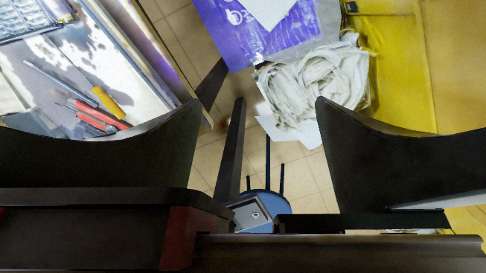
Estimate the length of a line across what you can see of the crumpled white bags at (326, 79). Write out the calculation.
Actual span: about 34.1 cm
Endpoints: (269, 106), (368, 60)
Span in the image = sqrt((368 - 269)^2 + (106 - 60)^2) = 109 px
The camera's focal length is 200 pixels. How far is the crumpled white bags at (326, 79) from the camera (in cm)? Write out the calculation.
Distance = focal length * actual span / span in the image = 200 * 34.1 / 109 = 62.6 cm
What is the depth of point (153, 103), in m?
0.314
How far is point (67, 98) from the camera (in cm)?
30.9
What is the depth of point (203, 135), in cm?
127.3
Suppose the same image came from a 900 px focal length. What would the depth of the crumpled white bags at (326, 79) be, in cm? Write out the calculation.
Distance = focal length * actual span / span in the image = 900 * 34.1 / 109 = 281.6 cm
